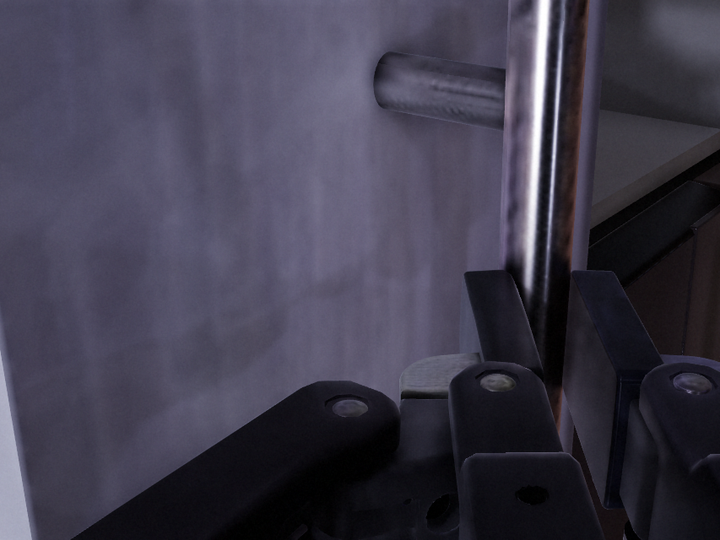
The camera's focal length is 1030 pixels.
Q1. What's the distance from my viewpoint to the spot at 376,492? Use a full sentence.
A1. The z-distance from the camera to the spot at 376,492 is 11.9 centimeters.

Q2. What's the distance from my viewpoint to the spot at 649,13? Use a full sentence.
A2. The z-distance from the camera to the spot at 649,13 is 82.3 centimeters.

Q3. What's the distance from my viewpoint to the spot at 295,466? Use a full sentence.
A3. The z-distance from the camera to the spot at 295,466 is 10.9 centimeters.

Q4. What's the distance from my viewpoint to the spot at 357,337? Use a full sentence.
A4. The z-distance from the camera to the spot at 357,337 is 18.5 centimeters.

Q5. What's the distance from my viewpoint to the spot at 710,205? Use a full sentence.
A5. The z-distance from the camera to the spot at 710,205 is 71.0 centimeters.

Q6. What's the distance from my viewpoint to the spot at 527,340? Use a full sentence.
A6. The z-distance from the camera to the spot at 527,340 is 14.3 centimeters.

